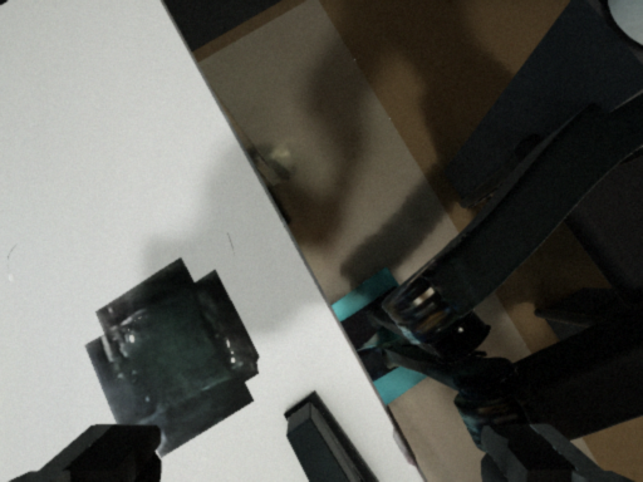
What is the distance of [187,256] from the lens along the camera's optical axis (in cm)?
31.6

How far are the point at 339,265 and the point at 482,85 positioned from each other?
2.427ft

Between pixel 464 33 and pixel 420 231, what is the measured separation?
2.239 feet

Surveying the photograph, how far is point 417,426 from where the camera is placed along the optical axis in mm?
954

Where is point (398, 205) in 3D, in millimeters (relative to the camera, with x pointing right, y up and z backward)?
(245, 114, -1041)

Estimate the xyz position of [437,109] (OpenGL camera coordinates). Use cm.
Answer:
(37.7, 42.6, -106.5)

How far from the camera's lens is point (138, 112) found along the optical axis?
0.343m

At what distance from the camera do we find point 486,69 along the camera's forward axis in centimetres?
106.2

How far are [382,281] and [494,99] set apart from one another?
0.685m

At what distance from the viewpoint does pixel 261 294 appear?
0.994 ft

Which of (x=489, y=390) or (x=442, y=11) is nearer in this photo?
(x=489, y=390)

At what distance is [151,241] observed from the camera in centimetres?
32.3

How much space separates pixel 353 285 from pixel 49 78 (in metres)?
0.839

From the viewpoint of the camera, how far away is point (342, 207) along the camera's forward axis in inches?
41.80

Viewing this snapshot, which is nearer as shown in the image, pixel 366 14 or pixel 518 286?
pixel 518 286

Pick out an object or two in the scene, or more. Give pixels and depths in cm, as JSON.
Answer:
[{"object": "black stapler", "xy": [304, 432], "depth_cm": 24.8}]

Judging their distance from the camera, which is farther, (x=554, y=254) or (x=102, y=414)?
(x=554, y=254)

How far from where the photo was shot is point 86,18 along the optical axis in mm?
366
